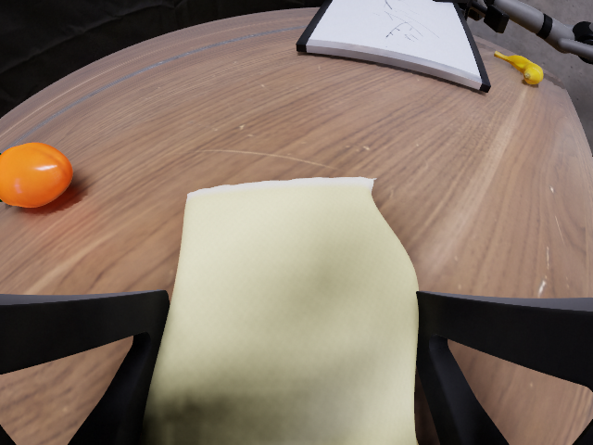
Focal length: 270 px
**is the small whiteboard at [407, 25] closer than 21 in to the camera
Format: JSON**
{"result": true}

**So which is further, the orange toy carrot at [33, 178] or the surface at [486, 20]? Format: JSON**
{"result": "surface at [486, 20]"}

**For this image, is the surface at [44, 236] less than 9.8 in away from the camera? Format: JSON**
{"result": true}

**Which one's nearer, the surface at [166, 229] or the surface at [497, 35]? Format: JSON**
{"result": "surface at [166, 229]"}

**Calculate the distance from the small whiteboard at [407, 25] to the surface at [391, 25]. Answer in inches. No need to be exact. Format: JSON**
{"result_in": 1}

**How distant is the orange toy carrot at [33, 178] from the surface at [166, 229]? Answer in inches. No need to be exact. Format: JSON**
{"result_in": 3}

